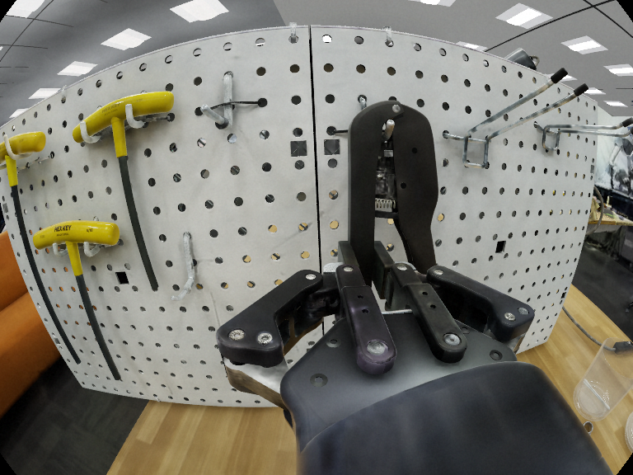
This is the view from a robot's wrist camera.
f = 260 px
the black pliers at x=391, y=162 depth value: 15 centimeters.
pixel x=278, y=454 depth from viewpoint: 23 centimeters.
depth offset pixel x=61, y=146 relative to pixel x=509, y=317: 8 centimeters.
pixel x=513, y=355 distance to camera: 7 centimeters.
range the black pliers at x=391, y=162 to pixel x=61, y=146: 30 centimeters.
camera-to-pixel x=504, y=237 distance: 24 centimeters.
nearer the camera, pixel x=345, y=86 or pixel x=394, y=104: Pixel x=394, y=104.
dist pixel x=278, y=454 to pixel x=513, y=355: 29 centimeters.
